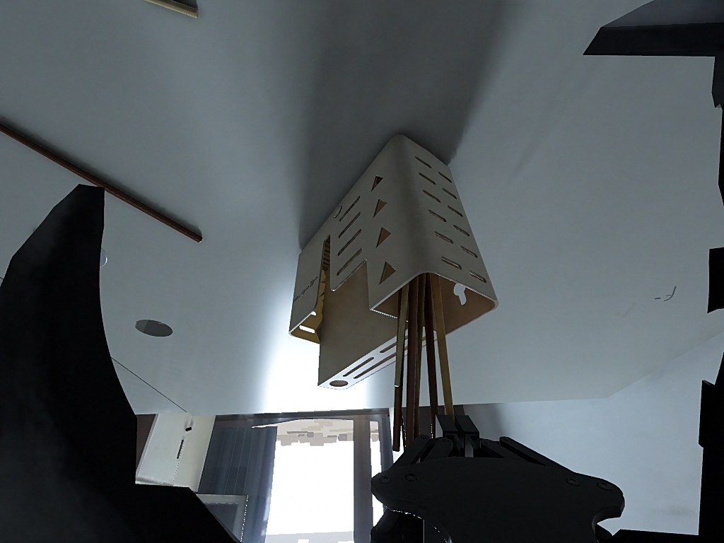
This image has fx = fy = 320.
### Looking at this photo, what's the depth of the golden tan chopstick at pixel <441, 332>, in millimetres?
Somewhere near 218 mm.

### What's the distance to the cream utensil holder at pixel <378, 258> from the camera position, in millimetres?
Close to 240 mm.

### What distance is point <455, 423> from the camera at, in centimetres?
I'd estimate 18.2 cm.

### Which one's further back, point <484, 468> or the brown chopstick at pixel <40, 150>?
I think the brown chopstick at pixel <40, 150>.

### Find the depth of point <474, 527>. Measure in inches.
3.9 in from the camera.

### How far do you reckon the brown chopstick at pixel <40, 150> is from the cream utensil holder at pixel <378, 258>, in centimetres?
Just about 32.6 cm.

